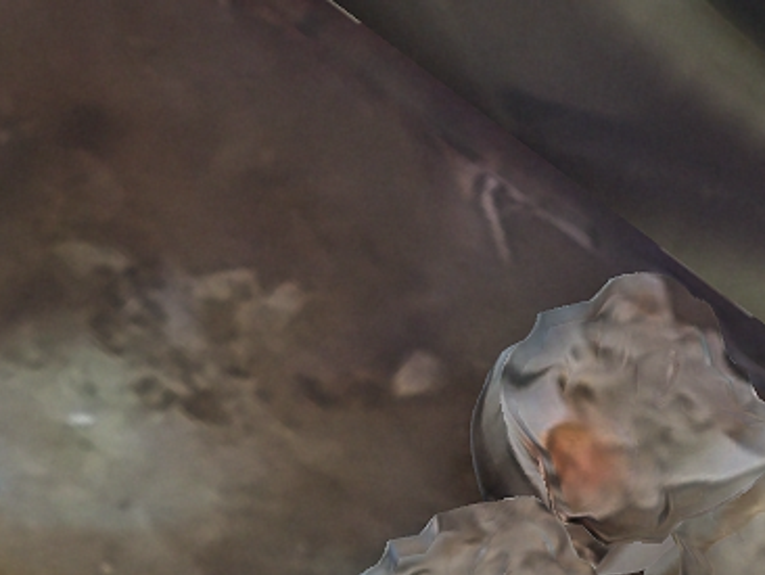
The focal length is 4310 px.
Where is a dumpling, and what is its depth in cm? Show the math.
Pixel: (682, 442)
Opposite edges: (535, 324), (688, 520)
Size in the image = sqrt((688 - 535)^2 + (520 - 324)^2) = 249 px
True size: about 3.4 cm
Distance = focal length * true size / size in the image = 4310 * 3.4 / 249 = 58.9 cm
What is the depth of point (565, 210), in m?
0.616
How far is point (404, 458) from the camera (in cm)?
59.6
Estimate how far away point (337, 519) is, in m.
0.591
